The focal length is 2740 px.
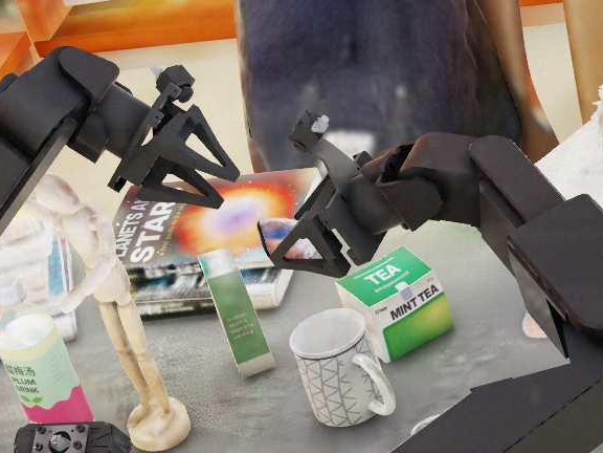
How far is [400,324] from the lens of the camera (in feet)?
9.139

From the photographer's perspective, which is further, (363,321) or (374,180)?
(363,321)

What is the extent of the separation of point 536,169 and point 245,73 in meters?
1.218

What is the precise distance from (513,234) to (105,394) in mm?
737

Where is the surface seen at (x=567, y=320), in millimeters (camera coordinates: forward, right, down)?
(2237, 218, 77)

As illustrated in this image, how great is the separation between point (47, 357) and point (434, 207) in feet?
1.678

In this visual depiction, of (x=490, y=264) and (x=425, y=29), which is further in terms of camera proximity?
(x=425, y=29)

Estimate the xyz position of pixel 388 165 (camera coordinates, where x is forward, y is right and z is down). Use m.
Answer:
(2.487, 0.079, -0.056)

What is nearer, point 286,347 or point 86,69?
point 86,69

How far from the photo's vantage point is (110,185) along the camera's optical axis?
2.584m

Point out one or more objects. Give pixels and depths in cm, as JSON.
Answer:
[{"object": "green white box", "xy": [403, 324], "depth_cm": 278.7}, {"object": "white patterned mug", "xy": [339, 364], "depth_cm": 268.6}, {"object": "green drink carton", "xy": [224, 280], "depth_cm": 278.7}, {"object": "clear juice bottle", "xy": [32, 358], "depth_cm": 275.0}]

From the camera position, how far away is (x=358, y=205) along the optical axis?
249.0cm

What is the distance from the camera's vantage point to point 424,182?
243.2 cm

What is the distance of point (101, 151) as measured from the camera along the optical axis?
256.4cm

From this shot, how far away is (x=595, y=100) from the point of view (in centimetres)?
339.9

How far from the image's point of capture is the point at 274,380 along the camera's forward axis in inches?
111.56

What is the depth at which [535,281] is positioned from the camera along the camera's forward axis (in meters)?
2.266

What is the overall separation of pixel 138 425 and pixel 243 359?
0.131 meters
